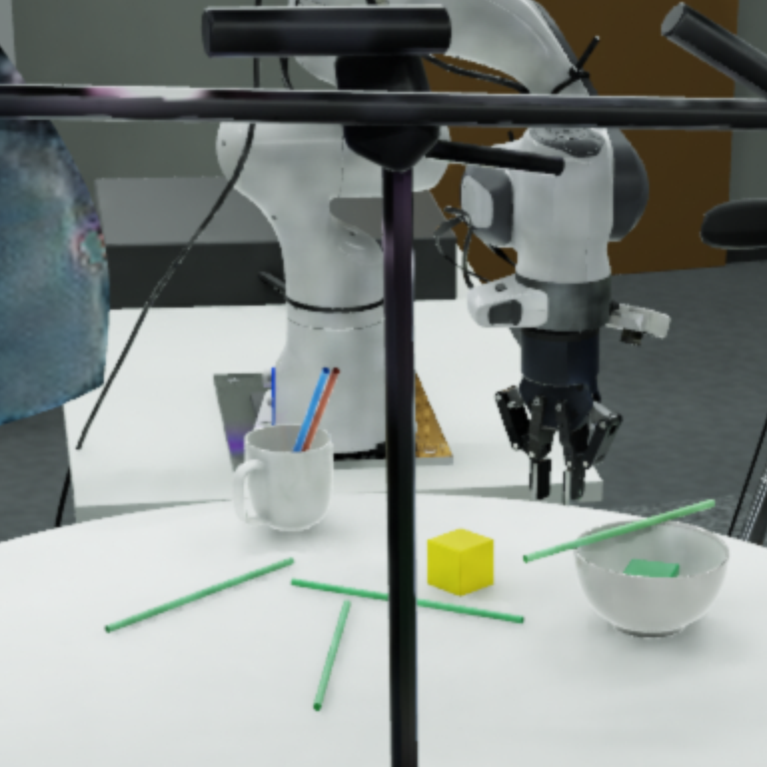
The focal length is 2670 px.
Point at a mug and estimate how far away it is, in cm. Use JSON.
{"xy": [284, 490], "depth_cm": 280.2}
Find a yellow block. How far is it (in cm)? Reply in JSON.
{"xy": [450, 554], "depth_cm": 269.1}
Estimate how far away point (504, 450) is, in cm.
311.0
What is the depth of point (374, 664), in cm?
254.7
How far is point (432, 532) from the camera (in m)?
2.862
